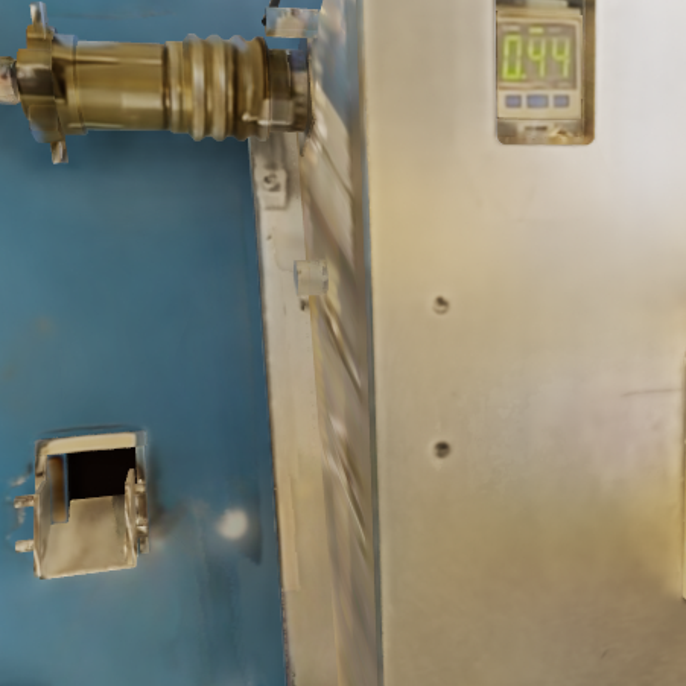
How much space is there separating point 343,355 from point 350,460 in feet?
0.119

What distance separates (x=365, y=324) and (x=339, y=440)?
0.233 feet

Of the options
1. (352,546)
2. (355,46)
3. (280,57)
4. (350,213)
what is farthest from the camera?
(280,57)

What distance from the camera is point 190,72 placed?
0.908 ft

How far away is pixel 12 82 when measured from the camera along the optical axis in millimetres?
281

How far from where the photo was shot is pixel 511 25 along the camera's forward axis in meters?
0.203

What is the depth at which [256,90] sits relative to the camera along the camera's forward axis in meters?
0.284

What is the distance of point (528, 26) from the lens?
0.204 m

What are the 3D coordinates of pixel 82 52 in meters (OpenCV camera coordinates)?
(-0.096, -0.108, 0.276)

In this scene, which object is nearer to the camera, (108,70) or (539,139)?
(539,139)

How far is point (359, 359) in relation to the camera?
22.9 centimetres

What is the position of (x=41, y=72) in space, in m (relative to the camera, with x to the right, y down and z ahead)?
(-0.110, -0.100, 0.275)

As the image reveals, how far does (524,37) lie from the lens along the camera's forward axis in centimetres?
20.4

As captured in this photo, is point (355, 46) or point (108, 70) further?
point (108, 70)

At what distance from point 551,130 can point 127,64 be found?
0.161 m

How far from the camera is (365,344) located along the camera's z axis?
21.9 cm

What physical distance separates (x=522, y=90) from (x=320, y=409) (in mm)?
164

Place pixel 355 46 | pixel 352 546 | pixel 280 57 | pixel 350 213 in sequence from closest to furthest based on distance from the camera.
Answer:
pixel 355 46
pixel 350 213
pixel 352 546
pixel 280 57

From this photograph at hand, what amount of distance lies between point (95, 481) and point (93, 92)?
0.555 feet

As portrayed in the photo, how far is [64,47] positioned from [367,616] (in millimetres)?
228

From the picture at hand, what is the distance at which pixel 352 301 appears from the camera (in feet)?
0.771

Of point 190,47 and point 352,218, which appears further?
point 190,47

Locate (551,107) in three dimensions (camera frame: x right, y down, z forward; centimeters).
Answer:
(6.1, -6.9, 20.9)
